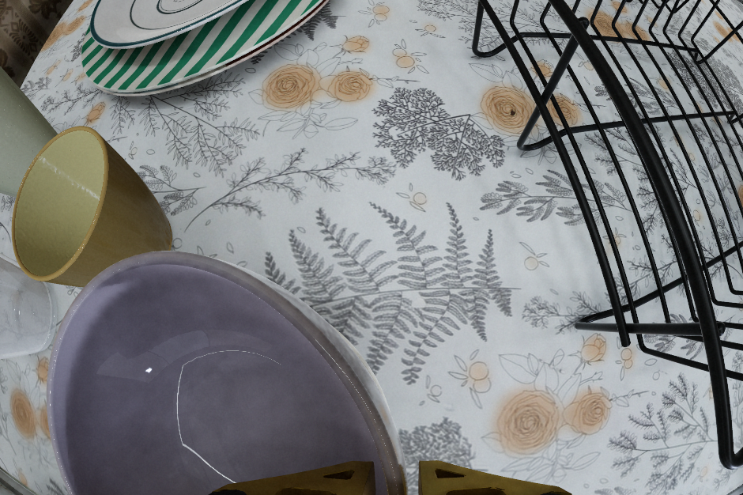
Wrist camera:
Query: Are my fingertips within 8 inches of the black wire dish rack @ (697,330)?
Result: yes
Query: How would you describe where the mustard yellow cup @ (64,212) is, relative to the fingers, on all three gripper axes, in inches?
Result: It's 7.4 inches left, 2.6 inches up and 2.6 inches forward.
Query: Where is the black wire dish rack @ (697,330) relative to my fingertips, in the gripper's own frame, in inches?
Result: In the end effector's own frame, reaching the black wire dish rack @ (697,330) takes a move of 3.5 inches right, 1.2 inches up and 0.3 inches forward.
